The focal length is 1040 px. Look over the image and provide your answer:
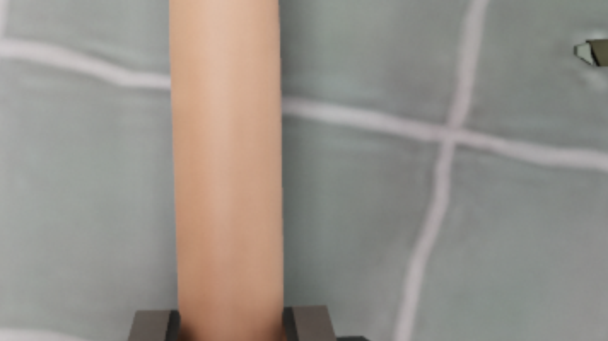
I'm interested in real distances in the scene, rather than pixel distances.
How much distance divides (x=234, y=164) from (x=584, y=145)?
0.072 meters

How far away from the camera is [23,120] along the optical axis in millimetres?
168

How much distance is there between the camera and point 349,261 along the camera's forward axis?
0.591 ft

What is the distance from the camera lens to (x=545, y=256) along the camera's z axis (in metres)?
0.185

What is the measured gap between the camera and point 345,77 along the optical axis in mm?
173

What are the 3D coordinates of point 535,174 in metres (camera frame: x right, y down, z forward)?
(0.040, 0.001, 0.182)

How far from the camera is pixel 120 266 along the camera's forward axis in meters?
0.175

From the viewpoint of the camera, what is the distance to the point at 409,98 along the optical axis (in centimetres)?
17.5

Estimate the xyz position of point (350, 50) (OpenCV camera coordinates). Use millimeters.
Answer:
(8, -20, 172)

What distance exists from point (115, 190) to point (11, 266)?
0.022 meters

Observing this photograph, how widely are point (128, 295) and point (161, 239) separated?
0.038 ft

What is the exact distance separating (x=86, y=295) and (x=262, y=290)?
0.149 feet

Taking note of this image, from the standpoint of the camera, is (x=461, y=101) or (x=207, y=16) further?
(x=461, y=101)

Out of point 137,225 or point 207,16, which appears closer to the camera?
point 207,16

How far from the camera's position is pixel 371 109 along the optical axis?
0.573 ft

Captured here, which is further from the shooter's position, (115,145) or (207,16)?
(115,145)

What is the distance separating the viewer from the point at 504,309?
0.613 feet
